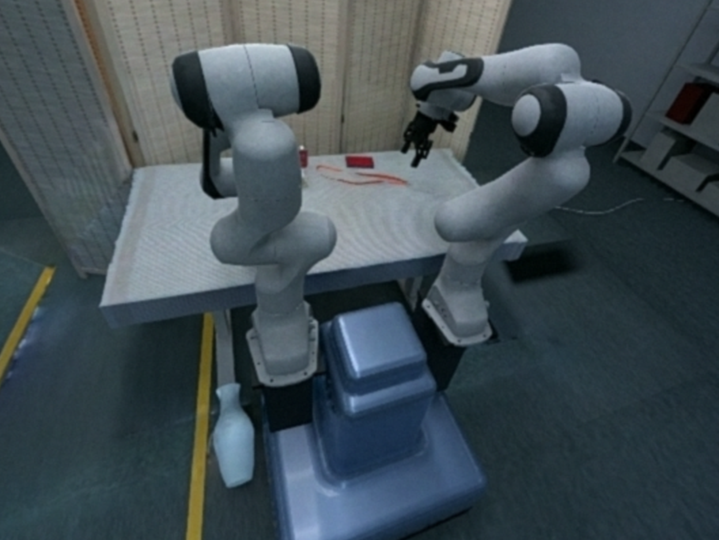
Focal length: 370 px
Which lies at the greater depth: the pale blue vase near (x=229, y=435) or pixel (x=222, y=125)?
The pale blue vase near (x=229, y=435), I'd say.

Along the viewing direction, how far away is pixel (x=129, y=57)?
That's 4.2 ft.

What depth would a depth sensor at the camera report for pixel (x=579, y=129)?
Looks like 1.9 ft.

Which is further off, pixel (x=118, y=200) or pixel (x=146, y=215)?
Pixel (x=118, y=200), it's more distant.

